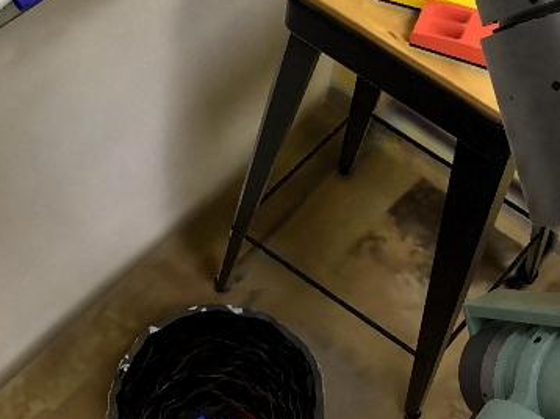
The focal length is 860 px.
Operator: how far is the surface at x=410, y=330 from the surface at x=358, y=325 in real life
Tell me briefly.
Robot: I get 0.10m.
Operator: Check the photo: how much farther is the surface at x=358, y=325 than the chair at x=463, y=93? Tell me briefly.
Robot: About 0.67m.
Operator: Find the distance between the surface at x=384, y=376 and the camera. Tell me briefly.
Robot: Roughly 1.54m.
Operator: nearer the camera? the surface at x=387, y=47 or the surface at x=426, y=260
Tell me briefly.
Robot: The surface at x=387, y=47 is closer.
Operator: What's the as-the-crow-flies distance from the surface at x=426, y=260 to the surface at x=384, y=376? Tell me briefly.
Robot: It comes to 0.26m.
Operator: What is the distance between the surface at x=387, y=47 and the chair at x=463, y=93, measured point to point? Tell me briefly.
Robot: They're about 0.10m apart.
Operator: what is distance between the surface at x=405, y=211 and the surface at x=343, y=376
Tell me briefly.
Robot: Straight line: 0.38m.
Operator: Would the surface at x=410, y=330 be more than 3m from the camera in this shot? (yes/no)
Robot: No
